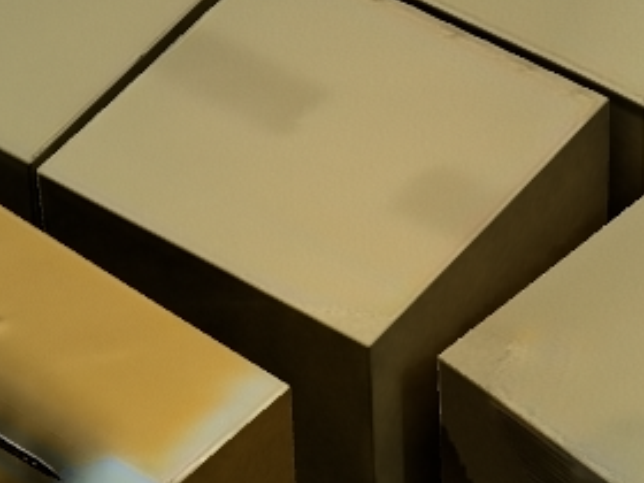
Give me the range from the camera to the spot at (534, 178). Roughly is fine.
243 centimeters.
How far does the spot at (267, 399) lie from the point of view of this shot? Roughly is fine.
227 centimeters.
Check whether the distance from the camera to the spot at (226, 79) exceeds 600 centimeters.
No.
